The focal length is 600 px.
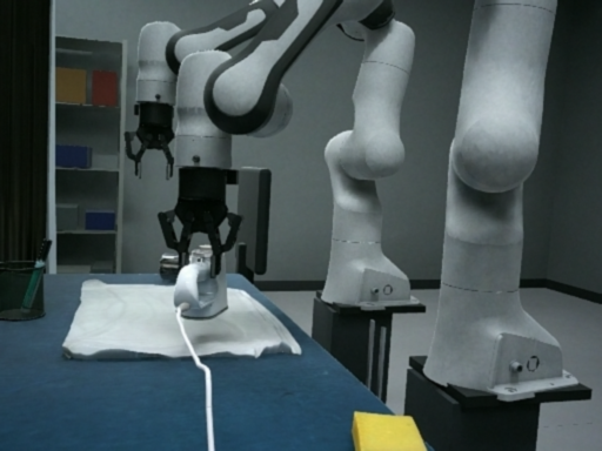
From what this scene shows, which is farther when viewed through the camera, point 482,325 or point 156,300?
point 156,300

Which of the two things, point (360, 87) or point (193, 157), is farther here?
point (360, 87)

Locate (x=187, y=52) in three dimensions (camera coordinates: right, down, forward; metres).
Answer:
(-0.231, -0.353, 1.222)

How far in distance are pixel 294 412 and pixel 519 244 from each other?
0.386 meters

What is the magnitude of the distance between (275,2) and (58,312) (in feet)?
2.531

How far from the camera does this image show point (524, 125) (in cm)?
74.9

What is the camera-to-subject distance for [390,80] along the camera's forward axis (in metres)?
1.289

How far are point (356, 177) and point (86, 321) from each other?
2.075 feet

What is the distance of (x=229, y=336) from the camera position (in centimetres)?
103.1

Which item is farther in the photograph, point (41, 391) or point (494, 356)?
point (494, 356)

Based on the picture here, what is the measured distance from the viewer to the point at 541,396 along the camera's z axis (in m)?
0.832

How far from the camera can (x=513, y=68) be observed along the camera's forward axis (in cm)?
79.3

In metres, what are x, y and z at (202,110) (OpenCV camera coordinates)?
(-0.147, -0.171, 0.896)

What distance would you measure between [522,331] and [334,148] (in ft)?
2.129

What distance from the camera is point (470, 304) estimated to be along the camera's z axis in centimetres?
83.7

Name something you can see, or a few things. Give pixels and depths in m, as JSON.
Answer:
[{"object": "white handheld steamer", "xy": [209, 301], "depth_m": 0.933}]

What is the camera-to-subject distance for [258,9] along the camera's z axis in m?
1.255

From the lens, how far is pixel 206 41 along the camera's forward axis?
123.2 cm
